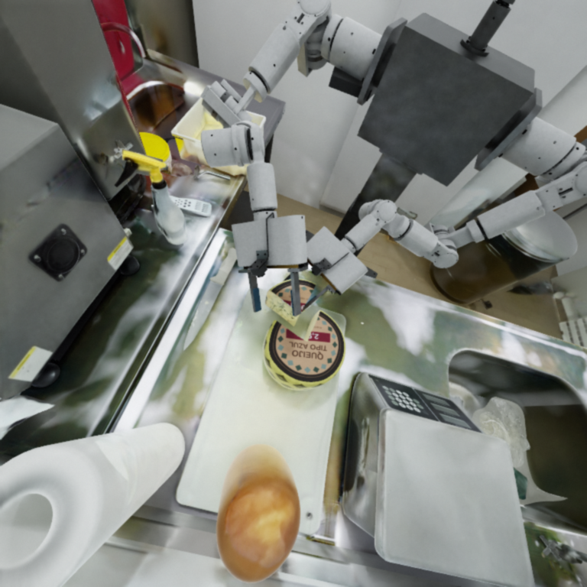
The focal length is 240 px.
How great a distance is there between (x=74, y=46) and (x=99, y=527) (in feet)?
2.338

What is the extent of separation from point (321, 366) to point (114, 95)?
760 millimetres

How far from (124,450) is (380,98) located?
0.870 m

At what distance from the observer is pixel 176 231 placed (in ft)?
2.258

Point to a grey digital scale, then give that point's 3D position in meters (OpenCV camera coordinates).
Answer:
[364, 432], at (0.158, 0.310, 0.537)

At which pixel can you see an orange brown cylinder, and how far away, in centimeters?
(251,483), 31.7 centimeters

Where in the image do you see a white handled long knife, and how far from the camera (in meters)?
(222, 271), 0.714 meters

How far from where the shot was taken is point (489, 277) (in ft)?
5.447

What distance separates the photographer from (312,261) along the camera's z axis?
2.016 ft

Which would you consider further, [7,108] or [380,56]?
[380,56]

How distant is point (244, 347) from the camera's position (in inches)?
24.89

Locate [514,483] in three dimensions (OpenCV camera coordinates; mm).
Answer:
(441, 379, 479)

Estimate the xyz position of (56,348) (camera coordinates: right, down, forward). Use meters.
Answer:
(-0.499, 0.117, 0.507)

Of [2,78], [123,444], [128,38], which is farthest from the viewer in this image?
[128,38]

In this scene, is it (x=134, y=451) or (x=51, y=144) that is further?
(x=51, y=144)

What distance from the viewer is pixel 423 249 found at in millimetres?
671

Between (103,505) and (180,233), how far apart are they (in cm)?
64.0

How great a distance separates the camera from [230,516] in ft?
0.952

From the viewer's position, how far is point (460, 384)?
1.003m

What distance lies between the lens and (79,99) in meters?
0.464

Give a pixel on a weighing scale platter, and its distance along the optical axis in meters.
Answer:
[455,532], 0.423 meters
